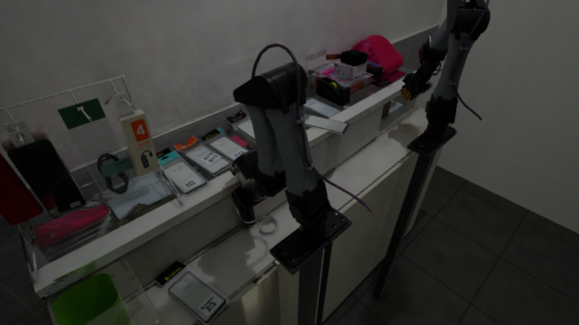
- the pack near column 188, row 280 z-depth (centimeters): 87.5
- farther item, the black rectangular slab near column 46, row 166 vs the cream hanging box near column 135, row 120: cream hanging box
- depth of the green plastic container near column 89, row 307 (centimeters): 71.7
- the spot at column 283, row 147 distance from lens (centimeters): 61.3
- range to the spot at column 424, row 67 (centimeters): 117.1
